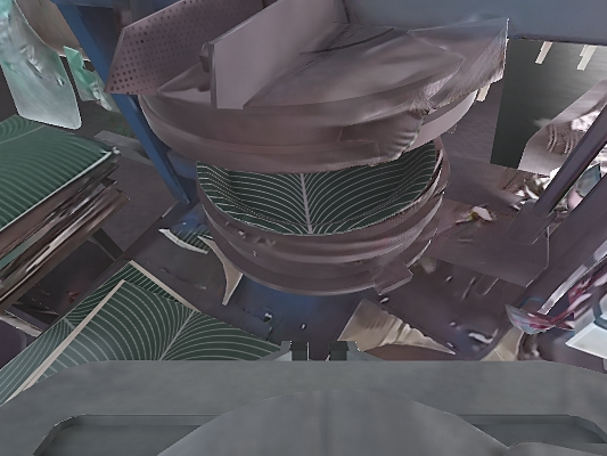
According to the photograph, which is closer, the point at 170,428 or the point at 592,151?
the point at 170,428

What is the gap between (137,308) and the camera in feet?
1.595

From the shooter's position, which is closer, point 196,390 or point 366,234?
point 196,390

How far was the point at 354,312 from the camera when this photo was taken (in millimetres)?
461

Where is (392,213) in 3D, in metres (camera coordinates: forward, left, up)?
(0.295, -0.088, 0.014)

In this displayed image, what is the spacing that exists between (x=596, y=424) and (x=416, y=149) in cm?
33.3

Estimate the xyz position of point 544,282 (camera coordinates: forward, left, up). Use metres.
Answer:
(0.351, -0.288, -0.064)

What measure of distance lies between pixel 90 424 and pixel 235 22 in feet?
0.892

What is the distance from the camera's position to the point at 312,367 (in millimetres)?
112

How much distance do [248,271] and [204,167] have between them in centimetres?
13.7

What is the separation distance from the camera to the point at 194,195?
656 millimetres

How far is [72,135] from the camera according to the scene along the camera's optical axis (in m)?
0.625

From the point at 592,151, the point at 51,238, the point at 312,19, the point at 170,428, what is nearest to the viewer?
the point at 170,428

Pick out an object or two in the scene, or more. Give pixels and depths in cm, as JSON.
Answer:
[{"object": "tan scrap", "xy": [367, 328], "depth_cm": 44.4}]

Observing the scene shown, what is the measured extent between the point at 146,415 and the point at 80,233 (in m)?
0.620

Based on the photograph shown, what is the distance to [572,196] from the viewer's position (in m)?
0.576

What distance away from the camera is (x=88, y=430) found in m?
0.083

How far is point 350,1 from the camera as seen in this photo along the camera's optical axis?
9.15 inches
